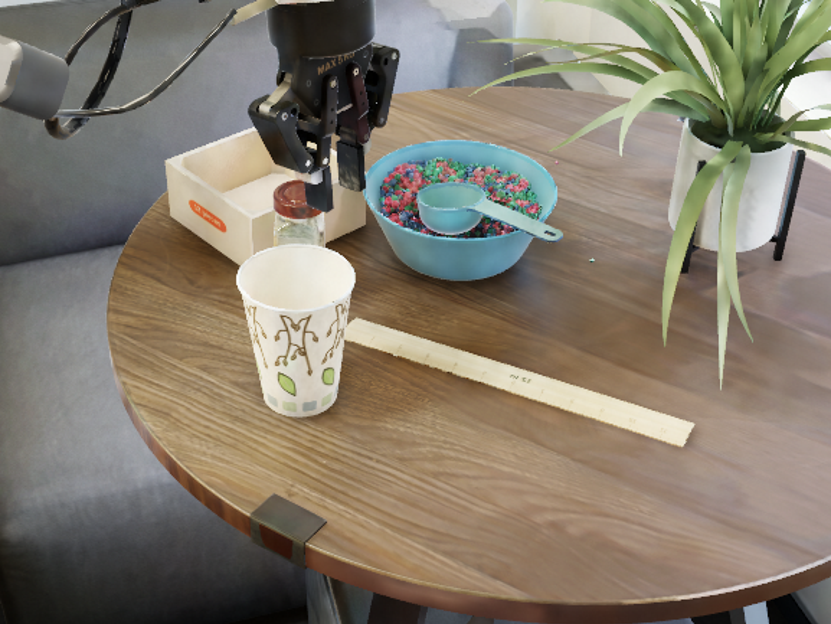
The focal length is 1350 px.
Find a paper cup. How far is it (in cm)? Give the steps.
Position in the image: (314, 319)
Endpoints: (288, 245), (326, 409)
Apparent span = √((326 - 288)² + (409 - 245)²) = 168 px
True span ≈ 13.1 cm
Depth = focal length · true span / apparent span = 1350 · 13.1 / 168 = 105.3 cm
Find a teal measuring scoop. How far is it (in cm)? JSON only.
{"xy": [439, 211], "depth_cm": 117.2}
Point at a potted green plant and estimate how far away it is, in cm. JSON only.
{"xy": [739, 160], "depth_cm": 112.9}
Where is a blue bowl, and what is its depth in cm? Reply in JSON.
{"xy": [441, 263], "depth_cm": 117.3}
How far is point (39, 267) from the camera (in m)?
2.317
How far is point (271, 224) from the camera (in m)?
1.181
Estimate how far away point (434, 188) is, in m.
1.219
